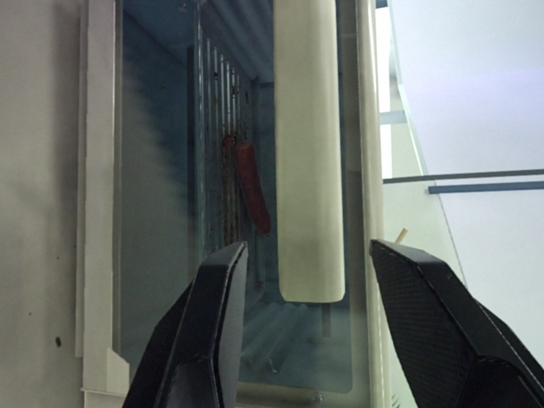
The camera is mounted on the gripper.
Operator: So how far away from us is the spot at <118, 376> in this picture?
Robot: 0.166 meters
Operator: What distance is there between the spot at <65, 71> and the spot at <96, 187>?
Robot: 0.083 meters
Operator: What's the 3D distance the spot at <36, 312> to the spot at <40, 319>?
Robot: 0.006 meters
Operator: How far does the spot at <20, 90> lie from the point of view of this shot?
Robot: 0.172 meters
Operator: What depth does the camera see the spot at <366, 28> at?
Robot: 0.154 meters
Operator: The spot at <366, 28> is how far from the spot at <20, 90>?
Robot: 0.179 meters
